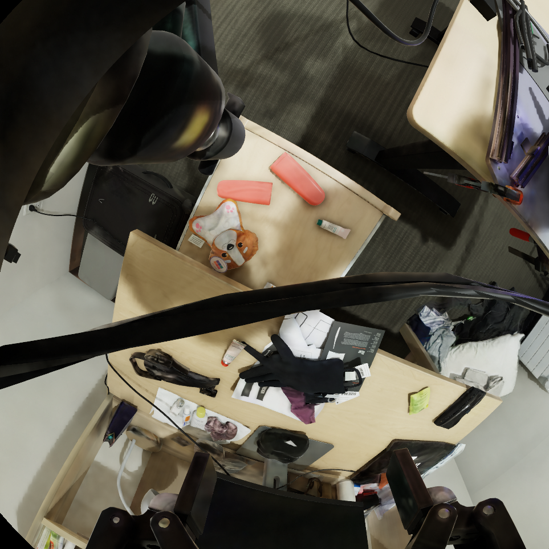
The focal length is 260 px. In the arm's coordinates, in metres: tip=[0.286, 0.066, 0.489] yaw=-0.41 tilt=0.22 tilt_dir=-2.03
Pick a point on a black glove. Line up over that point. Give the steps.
Black glove: pixel (283, 364)
Going straight down, the gripper lands at: (296, 237)
Error right in the picture: about -0.025 m
Error up in the picture: about -0.232 m
Picture right, in the arm's axes = (cos(yaw), sin(yaw)) = (cos(-0.41), sin(-0.41)) = (0.917, -0.399)
Picture up, in the arm's axes = (-sin(yaw), cos(yaw)) = (0.399, 0.917)
Move = error right * picture right + error up * picture up = -0.025 * (0.917, -0.399) + (-0.232) * (0.399, 0.917) = (-0.115, -0.203) m
Target = tip + move = (0.286, 0.066) + (-0.115, -0.203) = (0.171, -0.137) m
Distance to move = sqrt((-0.115)^2 + (-0.203)^2) = 0.233 m
Lined up before the move (within 0.02 m)? 0.233 >= 0.02, so no
